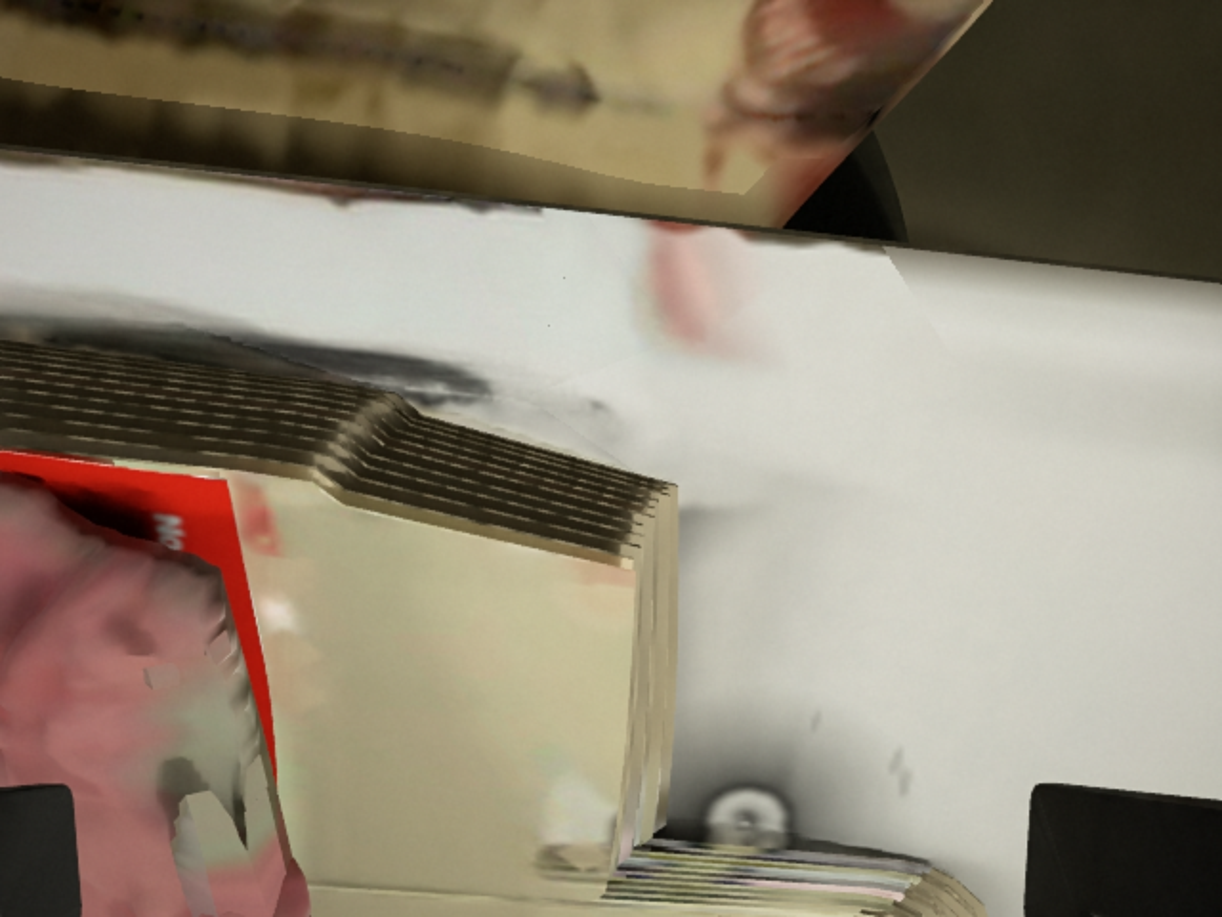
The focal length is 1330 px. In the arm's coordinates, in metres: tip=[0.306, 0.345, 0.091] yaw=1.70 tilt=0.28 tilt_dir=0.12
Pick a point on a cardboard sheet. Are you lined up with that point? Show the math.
Cardboard sheet: at (669, 725)
Spot straight below the gripper: (579, 386)
Error right in the picture: about 0.016 m
Error up in the picture: about -0.070 m
Picture right, in the arm's axes = (cos(yaw), sin(yaw)) = (cos(1.70), sin(1.70)) = (-0.129, 0.992)
Picture up, in the arm's axes = (-sin(yaw), cos(yaw)) = (-0.992, -0.129)
Move = error right * picture right + error up * picture up = 0.016 * (-0.129, 0.992) + (-0.070) * (-0.992, -0.129) = (0.067, 0.025) m
Goal = tip + move = (0.306, 0.345) + (0.067, 0.025) = (0.373, 0.370) m
Length of the move = sqrt(0.067^2 + 0.025^2) = 0.072 m
Lined up (within 0.02 m)? 0.072 >= 0.02, so no
